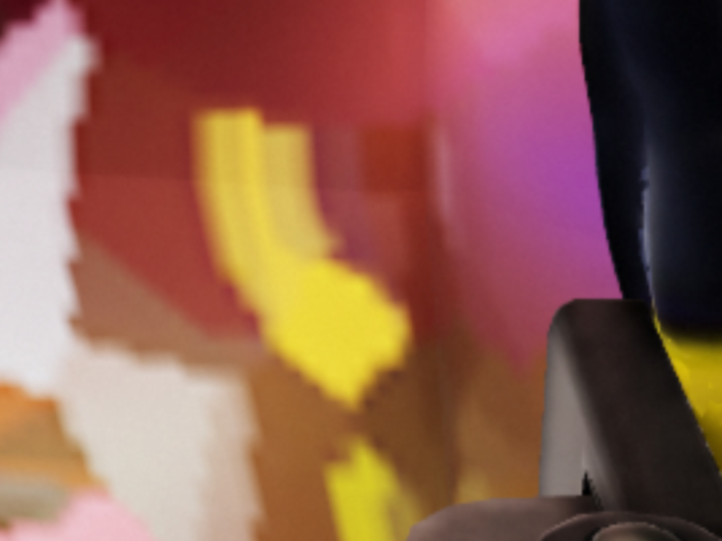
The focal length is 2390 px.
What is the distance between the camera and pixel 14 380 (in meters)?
0.284

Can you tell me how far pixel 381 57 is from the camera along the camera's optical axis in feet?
0.826

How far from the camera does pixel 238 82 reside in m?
0.259

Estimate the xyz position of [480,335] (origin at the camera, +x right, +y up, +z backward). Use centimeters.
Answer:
(1.3, -0.7, -25.3)

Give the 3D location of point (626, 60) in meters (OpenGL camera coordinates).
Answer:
(0.019, 0.015, -0.169)

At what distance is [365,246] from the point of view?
25.7cm

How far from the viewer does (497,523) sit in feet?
0.460

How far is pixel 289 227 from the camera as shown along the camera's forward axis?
26.0cm

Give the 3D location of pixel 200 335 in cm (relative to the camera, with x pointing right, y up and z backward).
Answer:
(-1.8, -0.7, -27.1)

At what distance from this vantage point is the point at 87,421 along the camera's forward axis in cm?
28.3

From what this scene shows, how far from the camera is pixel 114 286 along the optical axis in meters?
0.273

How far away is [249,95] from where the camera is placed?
259 millimetres

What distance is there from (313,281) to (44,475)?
0.049 meters

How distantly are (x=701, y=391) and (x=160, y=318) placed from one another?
12.2 cm
